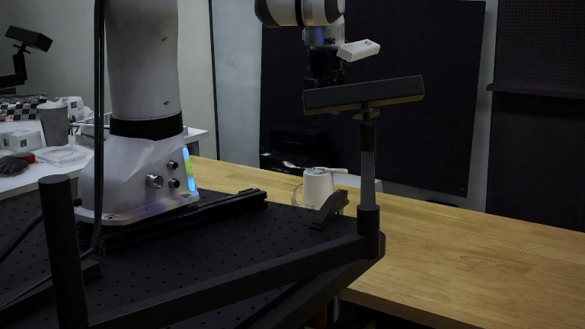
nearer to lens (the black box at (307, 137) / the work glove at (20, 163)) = work glove
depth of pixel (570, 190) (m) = 2.12
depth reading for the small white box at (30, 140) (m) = 2.25
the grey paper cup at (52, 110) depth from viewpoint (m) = 2.22
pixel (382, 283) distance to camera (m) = 1.37
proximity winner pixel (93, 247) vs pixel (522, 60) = pixel (93, 247)
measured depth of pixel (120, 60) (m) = 1.07
